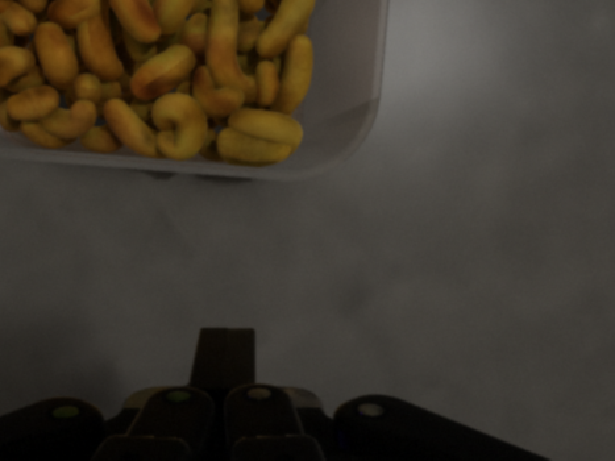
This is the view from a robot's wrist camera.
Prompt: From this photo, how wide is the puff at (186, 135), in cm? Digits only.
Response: 2.1

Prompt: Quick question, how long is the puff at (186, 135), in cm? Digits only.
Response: 3.0

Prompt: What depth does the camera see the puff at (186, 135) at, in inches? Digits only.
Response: 11.5

